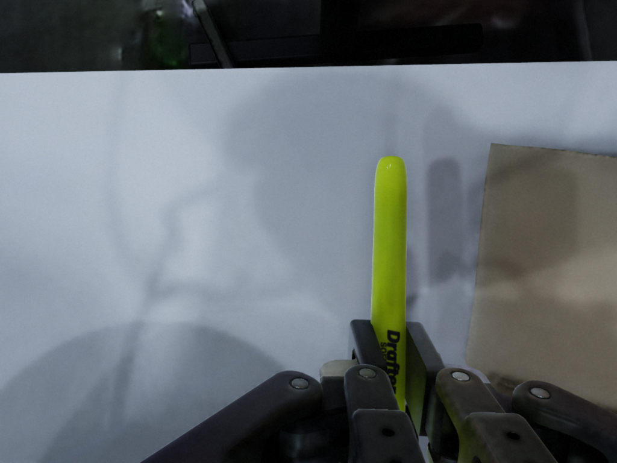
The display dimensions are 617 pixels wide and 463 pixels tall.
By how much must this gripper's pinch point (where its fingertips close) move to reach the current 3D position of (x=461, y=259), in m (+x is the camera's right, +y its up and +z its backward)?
(0.040, 0.029, -0.034)

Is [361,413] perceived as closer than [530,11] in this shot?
Yes

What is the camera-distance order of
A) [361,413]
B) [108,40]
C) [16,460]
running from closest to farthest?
1. [361,413]
2. [16,460]
3. [108,40]

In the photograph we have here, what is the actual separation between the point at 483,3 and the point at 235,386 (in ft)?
3.41

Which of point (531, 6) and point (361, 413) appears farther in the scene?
point (531, 6)

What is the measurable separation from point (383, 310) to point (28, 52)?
1092 millimetres

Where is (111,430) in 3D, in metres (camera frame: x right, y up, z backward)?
(-0.082, -0.083, -0.193)

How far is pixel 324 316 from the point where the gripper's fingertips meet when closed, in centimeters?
3.7

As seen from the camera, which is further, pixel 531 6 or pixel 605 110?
pixel 531 6

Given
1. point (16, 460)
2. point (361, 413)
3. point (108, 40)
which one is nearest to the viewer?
point (361, 413)

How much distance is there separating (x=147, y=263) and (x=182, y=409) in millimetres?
64

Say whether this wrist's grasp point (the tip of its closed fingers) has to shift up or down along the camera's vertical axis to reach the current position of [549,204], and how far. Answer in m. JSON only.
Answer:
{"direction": "up", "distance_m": 0.053}

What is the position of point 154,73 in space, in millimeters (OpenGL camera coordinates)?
(-70, 72, -210)

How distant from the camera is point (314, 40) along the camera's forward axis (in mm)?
928

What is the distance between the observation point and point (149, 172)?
0.673ft

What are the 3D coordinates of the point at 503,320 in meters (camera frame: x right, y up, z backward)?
(0.082, -0.037, -0.194)

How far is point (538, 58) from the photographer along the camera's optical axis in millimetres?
968

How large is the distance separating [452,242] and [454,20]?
36.61 inches

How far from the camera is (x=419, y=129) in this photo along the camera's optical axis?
0.21 m

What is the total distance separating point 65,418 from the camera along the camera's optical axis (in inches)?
7.62

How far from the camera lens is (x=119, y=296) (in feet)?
0.65

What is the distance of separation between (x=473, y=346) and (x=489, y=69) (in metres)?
0.12

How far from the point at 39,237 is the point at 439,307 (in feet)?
0.58

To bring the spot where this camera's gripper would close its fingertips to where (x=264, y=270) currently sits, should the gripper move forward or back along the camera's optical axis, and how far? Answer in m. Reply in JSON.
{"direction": "forward", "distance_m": 0.033}

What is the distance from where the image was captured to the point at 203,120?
0.21 metres

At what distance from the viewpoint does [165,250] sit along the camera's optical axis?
0.660 ft

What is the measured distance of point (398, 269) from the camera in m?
0.16
